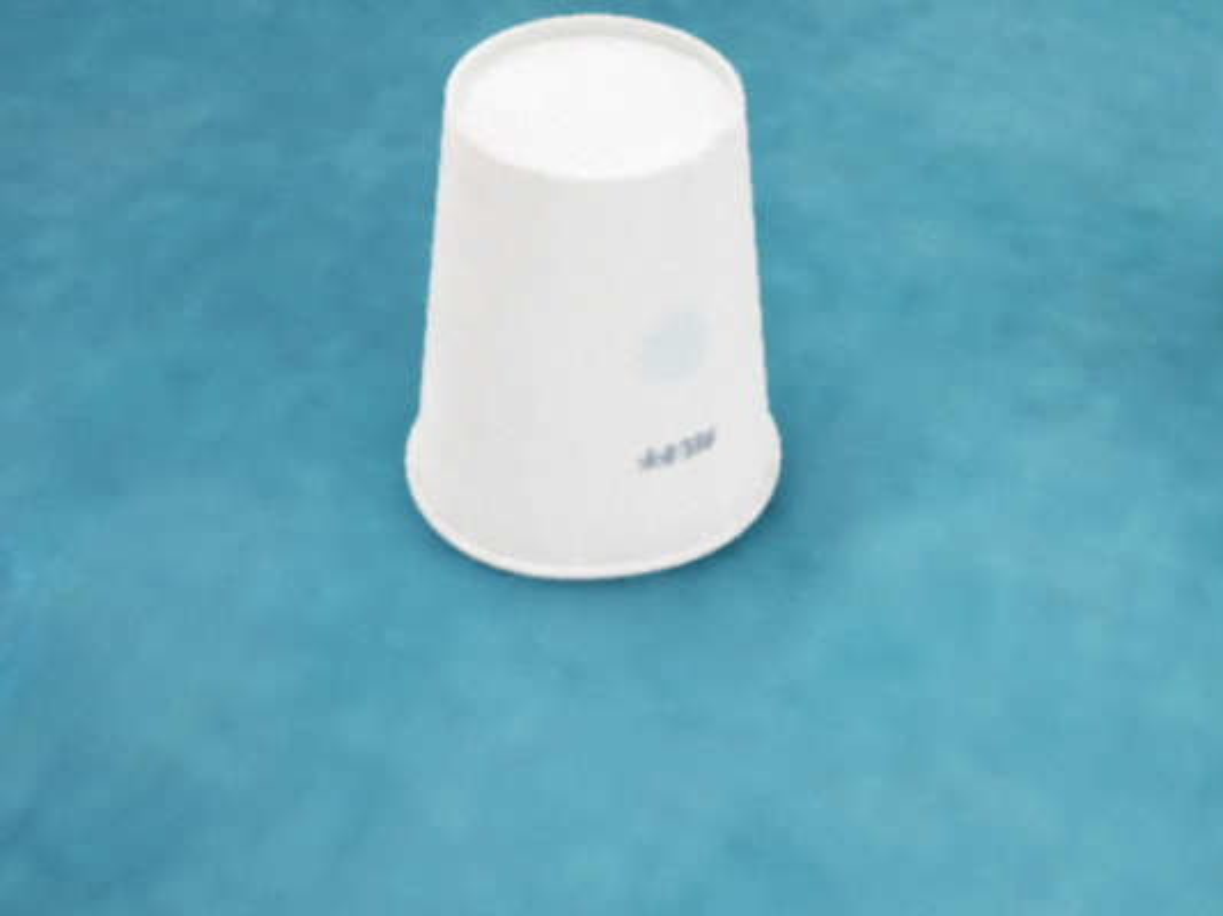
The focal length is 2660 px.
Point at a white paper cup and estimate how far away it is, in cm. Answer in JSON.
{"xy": [604, 379], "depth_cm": 46.9}
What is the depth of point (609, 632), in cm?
48.4
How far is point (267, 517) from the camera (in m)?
0.504
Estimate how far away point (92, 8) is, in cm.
63.5
